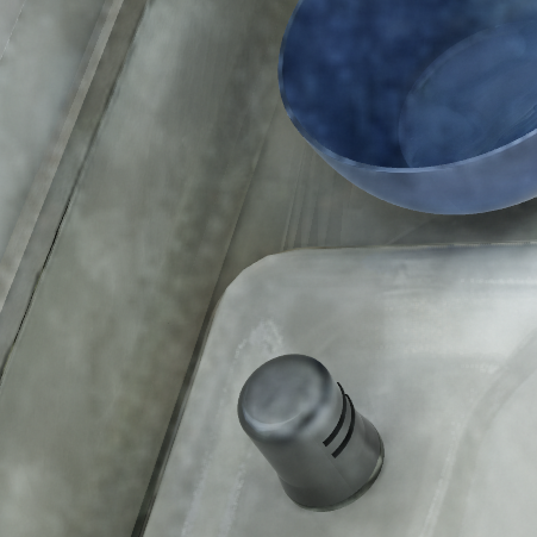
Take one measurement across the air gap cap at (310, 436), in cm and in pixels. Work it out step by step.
True span ~ 6.8 cm
Endpoints: (255, 370), (360, 496)
Apparent span = sqrt((360 - 255)**2 + (496 - 370)**2) = 164 px
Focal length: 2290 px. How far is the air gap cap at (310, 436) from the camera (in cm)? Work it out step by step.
Distance from the camera = focal length * true span / apparent span = 2290 * 6.8 / 164 = 95.0 cm
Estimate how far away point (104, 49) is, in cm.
103.2
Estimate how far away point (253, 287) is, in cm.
101.0
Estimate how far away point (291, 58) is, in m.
1.029
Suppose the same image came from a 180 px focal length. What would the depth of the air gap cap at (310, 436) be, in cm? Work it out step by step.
Distance from the camera = focal length * true span / apparent span = 180 * 6.8 / 164 = 7.5 cm
